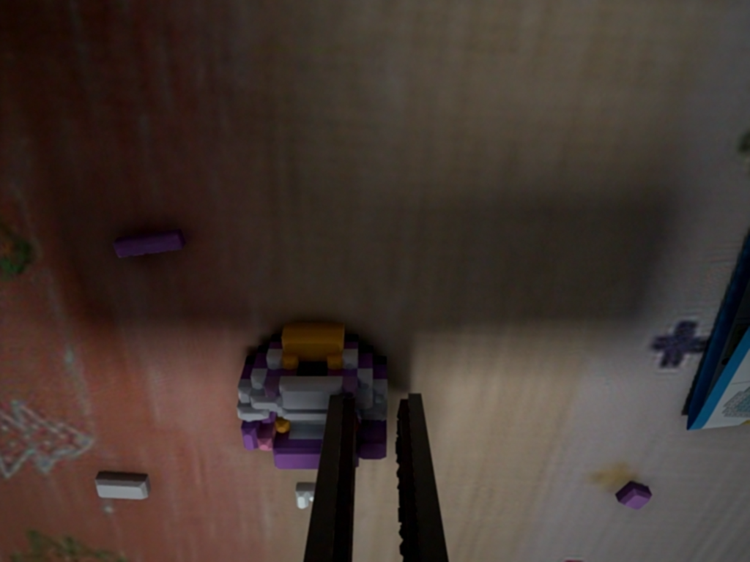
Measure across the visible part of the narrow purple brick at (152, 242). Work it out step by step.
Real size ≈ 1.6 cm
Endpoints: (114, 248), (184, 238)
Size in the image = √((184 - 114)² + (248 - 238)²) = 71 px
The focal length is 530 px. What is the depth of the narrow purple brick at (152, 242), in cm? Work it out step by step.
Distance = focal length × real size / size in the image = 530 × 1.6 / 71 = 11.9 cm
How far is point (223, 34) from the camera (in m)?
0.108
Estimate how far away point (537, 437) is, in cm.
17.2
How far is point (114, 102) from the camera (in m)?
0.115
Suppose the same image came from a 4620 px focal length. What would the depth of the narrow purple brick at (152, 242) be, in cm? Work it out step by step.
Distance = focal length × real size / size in the image = 4620 × 1.6 / 71 = 104.1 cm
